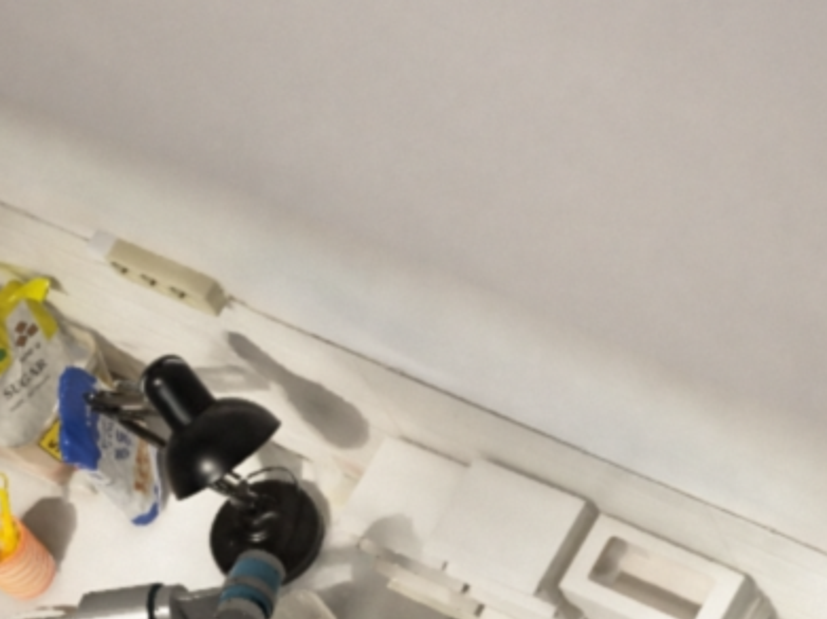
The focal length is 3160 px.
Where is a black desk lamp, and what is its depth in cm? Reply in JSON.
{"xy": [218, 427], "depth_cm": 383.6}
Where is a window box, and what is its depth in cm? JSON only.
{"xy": [711, 596], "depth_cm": 377.0}
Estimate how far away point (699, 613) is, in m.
3.76
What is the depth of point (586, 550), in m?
3.83
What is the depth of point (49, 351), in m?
4.30
